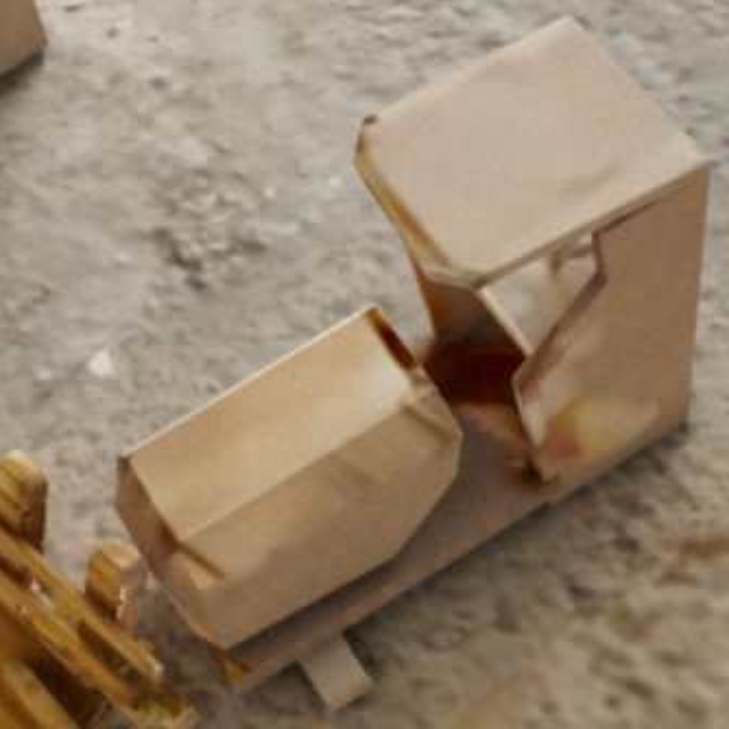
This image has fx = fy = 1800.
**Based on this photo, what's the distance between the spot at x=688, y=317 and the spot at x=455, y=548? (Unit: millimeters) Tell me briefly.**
146mm

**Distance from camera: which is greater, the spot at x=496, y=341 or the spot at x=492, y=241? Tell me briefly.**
It would be the spot at x=496, y=341.

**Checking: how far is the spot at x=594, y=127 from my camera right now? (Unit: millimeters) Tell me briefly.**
Depth: 706mm.

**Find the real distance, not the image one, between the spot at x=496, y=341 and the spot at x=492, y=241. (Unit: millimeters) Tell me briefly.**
172mm or so.

